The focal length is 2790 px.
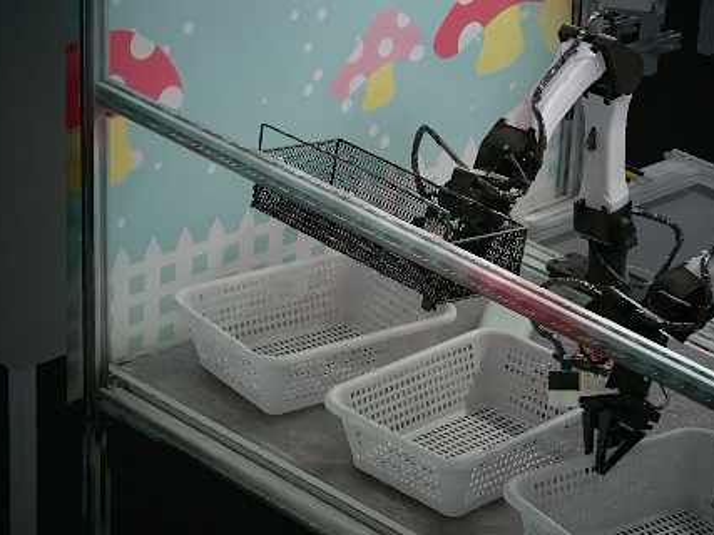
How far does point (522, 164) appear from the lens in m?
3.98

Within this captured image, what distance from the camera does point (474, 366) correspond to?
396.2cm

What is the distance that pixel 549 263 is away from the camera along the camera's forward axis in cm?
439.3

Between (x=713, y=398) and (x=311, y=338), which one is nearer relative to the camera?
(x=713, y=398)

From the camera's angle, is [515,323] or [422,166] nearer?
[515,323]

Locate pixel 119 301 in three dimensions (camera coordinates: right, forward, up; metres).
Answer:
(-0.347, 4.079, -0.050)

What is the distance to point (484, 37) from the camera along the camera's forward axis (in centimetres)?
444.1

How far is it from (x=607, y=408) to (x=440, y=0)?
3.098ft

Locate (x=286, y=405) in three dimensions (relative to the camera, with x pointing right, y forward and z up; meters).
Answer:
(-0.099, 3.929, -0.194)

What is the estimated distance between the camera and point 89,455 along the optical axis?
4.12m

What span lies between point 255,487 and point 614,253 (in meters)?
0.77

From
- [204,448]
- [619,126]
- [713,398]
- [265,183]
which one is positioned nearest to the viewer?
[713,398]

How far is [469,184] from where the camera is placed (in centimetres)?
393.6

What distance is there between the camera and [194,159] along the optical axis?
4084 mm

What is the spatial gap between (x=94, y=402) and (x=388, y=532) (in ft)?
1.90

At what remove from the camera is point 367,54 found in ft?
13.97

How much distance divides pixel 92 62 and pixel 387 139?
66.6 centimetres

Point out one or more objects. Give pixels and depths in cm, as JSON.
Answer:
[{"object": "black wire basket", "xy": [460, 243], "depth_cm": 347.4}, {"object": "white plastic basket", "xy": [701, 448], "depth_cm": 372.3}]
